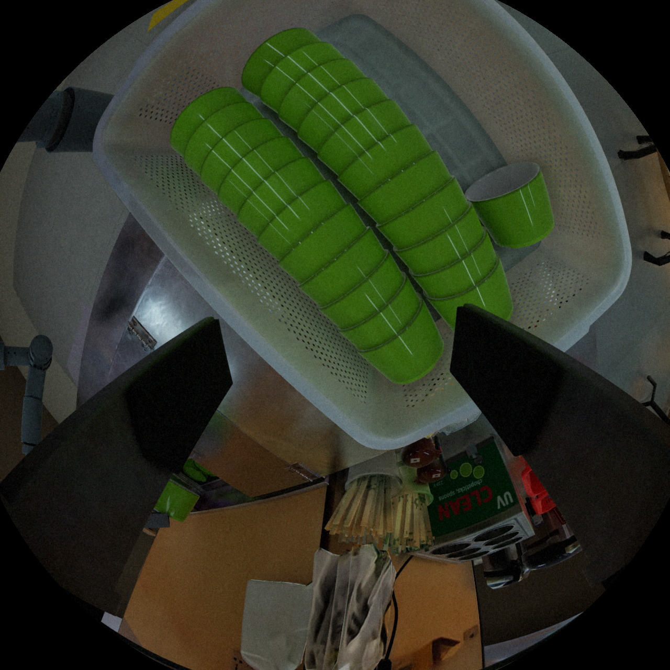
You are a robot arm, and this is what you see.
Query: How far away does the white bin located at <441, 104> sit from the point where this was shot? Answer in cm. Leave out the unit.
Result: 22.3
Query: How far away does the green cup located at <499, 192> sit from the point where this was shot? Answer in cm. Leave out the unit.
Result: 26.8
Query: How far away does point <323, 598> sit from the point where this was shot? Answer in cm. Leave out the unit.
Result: 21.9
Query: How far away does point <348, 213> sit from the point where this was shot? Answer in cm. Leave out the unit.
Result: 23.9
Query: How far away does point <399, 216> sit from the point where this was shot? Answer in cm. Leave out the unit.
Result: 22.1
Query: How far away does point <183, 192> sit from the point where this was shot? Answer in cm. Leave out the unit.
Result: 22.8
